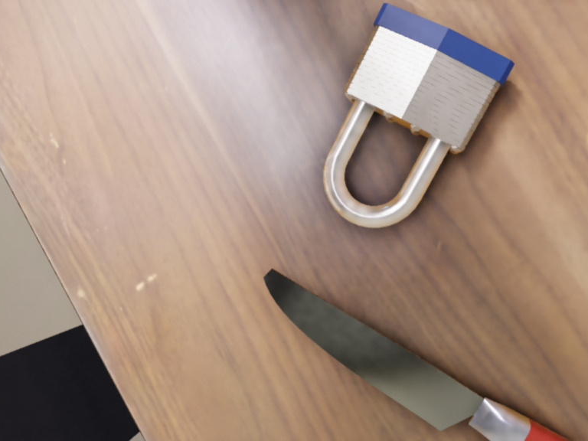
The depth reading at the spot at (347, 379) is 20.8 cm.
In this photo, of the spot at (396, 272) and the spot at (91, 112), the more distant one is the spot at (91, 112).
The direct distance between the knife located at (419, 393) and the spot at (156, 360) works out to 12.7 cm.
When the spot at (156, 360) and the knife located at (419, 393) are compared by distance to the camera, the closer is the knife located at (419, 393).
